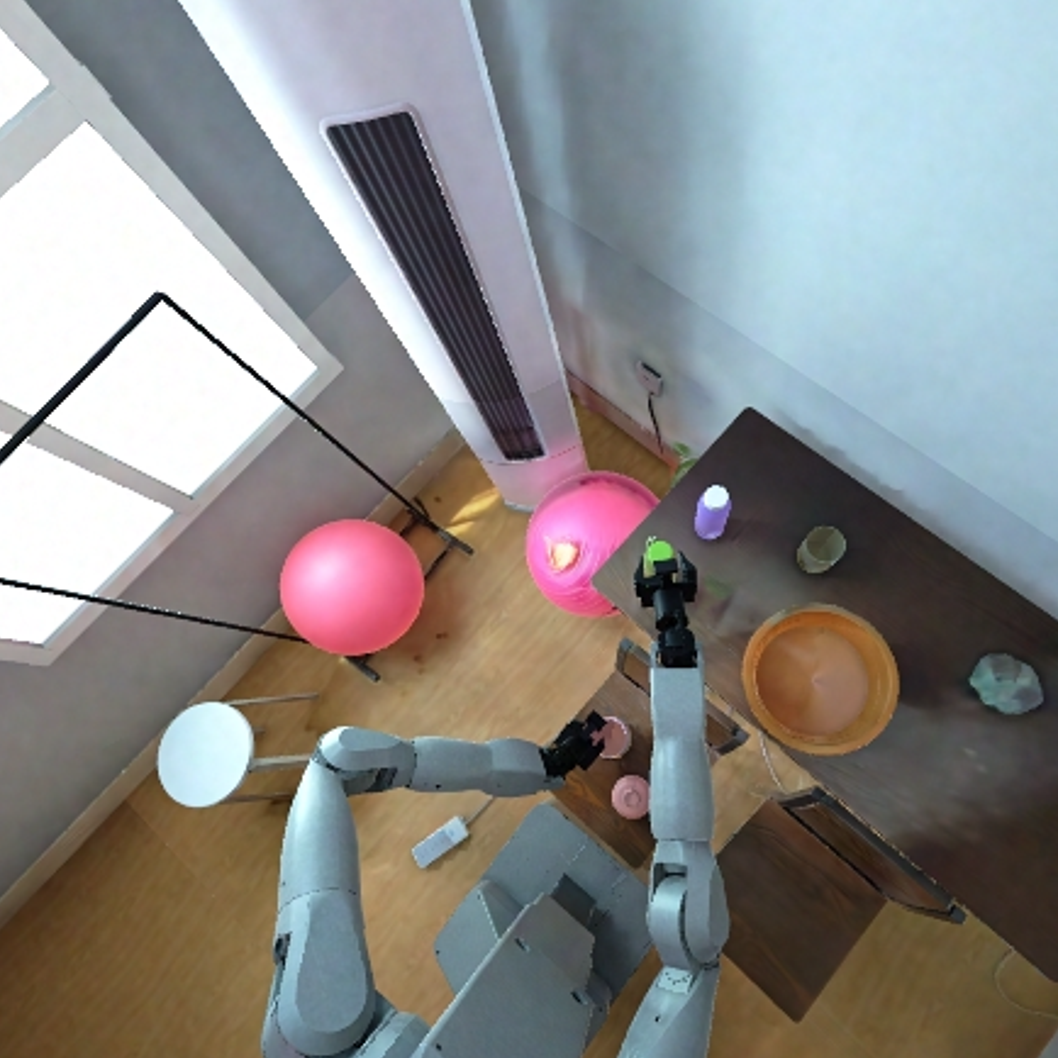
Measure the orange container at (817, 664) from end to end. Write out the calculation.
Actual size ≈ 29.6 cm
Endpoints: (746, 654), (896, 704)
Apparent size = √((896 − 746)² + (704 − 654)²) = 158 px
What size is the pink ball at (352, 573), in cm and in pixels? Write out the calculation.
Actual size ≈ 44.6 cm
Endpoints: (352, 519), (352, 655)
Apparent size = 655 − 519 = 136 px
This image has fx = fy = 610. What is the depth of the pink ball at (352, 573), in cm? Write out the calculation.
Distance from the camera = focal length × actual size ÷ apparent size = 610 × 44.6 ÷ 136 = 200.0 cm
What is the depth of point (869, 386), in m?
1.20
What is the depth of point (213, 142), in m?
1.14
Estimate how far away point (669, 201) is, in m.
1.20
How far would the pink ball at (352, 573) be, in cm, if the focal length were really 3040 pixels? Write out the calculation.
Distance from the camera = focal length × actual size ÷ apparent size = 3040 × 44.6 ÷ 136 = 996.9 cm
